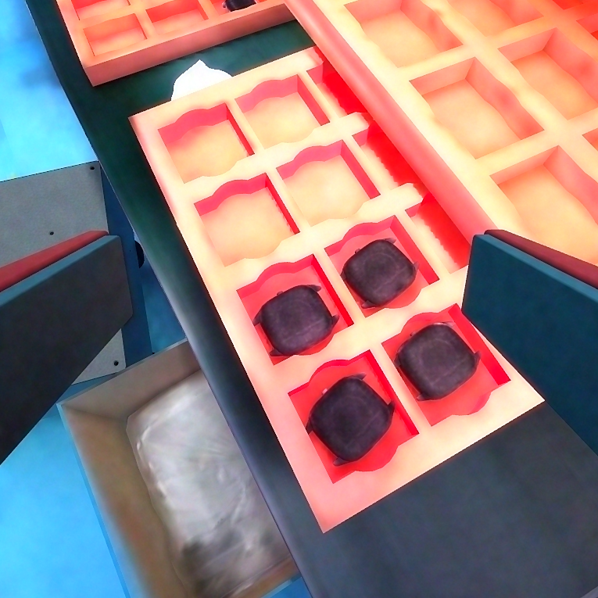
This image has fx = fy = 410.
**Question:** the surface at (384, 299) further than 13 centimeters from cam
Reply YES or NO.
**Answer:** YES.

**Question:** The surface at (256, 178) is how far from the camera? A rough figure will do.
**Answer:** Approximately 31 centimeters.

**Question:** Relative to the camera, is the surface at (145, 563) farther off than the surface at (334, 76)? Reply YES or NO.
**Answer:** YES.

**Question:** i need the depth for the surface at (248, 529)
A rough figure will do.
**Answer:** Approximately 64 centimeters.

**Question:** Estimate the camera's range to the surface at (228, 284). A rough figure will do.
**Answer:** Approximately 28 centimeters.

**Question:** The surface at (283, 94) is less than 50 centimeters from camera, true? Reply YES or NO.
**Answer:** YES.

